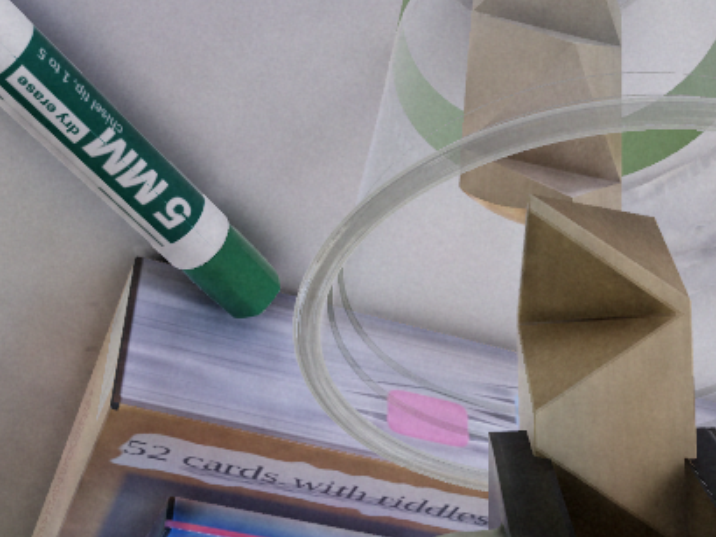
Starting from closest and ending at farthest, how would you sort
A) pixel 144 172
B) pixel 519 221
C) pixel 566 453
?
pixel 566 453 < pixel 519 221 < pixel 144 172

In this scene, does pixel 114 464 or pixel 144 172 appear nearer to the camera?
pixel 144 172

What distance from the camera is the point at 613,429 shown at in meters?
0.15

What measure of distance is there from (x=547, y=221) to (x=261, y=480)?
7.35 inches

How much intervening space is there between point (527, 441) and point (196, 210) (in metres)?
0.15

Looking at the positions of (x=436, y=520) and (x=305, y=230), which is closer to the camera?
(x=305, y=230)

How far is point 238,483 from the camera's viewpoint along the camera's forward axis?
325mm

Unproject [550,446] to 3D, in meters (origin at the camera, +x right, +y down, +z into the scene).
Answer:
(0.026, 0.024, 0.153)

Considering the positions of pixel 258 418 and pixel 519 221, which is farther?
pixel 258 418

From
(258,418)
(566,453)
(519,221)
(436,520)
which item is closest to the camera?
(566,453)

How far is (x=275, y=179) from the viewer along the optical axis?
0.30 m

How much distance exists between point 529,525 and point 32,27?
17.4 cm

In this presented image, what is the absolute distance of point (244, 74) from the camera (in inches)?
10.83

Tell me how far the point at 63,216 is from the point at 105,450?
64 mm

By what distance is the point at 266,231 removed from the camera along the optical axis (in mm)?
318

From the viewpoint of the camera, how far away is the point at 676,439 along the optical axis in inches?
6.01

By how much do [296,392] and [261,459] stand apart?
2.0cm

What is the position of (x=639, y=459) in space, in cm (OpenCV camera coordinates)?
(3.7, 2.5, 15.3)

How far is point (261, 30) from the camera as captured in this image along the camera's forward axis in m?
0.27

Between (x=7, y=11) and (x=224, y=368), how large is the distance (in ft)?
0.36

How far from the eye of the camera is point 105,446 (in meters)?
0.31

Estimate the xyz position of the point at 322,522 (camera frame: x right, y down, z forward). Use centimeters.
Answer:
(-1.0, 7.5, 34.2)

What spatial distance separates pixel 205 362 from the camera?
0.31 metres
